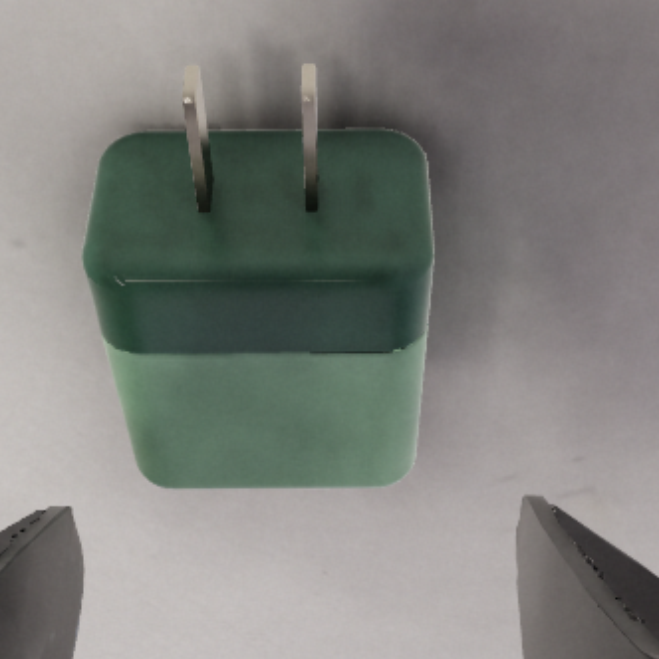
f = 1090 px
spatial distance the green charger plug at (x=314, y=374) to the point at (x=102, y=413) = 63 mm.
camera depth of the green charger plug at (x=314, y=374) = 137 mm.
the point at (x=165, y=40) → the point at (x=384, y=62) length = 26 mm.
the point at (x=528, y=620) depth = 135 mm.
